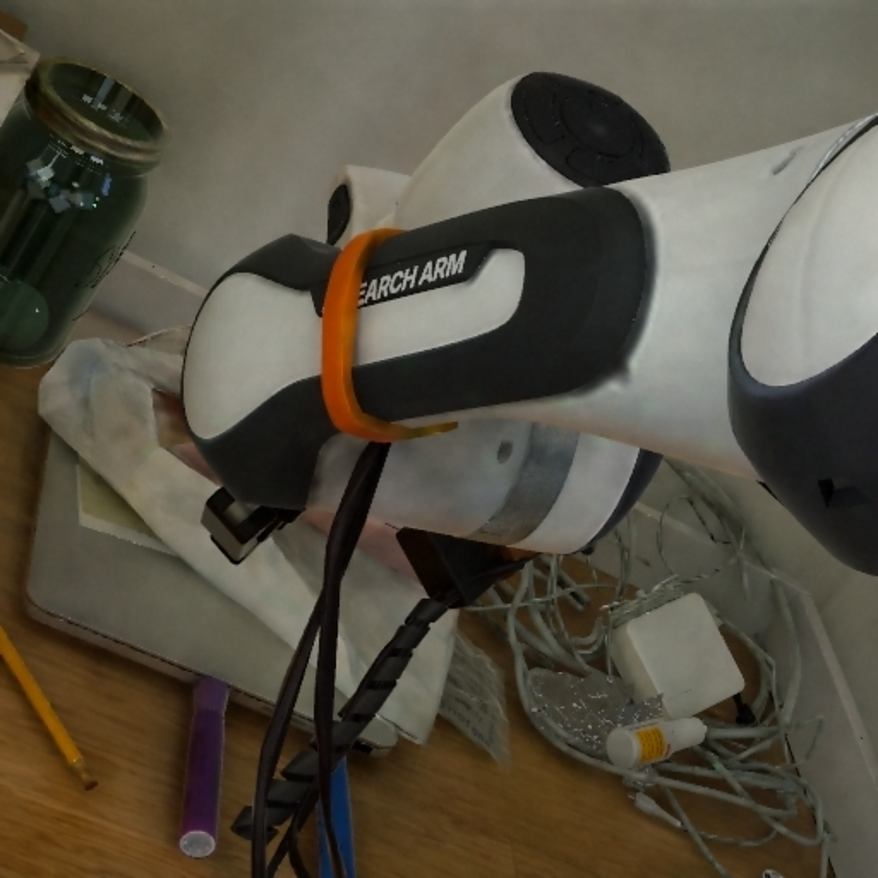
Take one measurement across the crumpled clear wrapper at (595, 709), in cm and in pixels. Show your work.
Actual size ≈ 4.7 cm
Opposite edges: (590, 747), (600, 674)
Apparent size = √((600 − 590)² + (747 − 674)²) = 74 px
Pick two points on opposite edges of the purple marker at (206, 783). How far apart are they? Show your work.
Actual size ≈ 1.7 cm
Opposite edges: (185, 782), (221, 784)
Apparent size = √((221 − 185)² + (784 − 782)²) = 36 px
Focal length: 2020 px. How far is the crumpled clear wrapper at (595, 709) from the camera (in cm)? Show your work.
Depth = focal length × actual size / apparent size = 2020 × 4.7 / 74 = 128.3 cm
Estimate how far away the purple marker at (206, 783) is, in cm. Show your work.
Depth = focal length × actual size / apparent size = 2020 × 1.7 / 36 = 95.4 cm
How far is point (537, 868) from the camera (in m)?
1.106
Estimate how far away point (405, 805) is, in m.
1.084
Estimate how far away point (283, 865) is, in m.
0.990
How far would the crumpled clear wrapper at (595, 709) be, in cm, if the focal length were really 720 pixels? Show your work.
Depth = focal length × actual size / apparent size = 720 × 4.7 / 74 = 45.7 cm
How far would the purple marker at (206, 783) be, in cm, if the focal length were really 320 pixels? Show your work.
Depth = focal length × actual size / apparent size = 320 × 1.7 / 36 = 15.1 cm
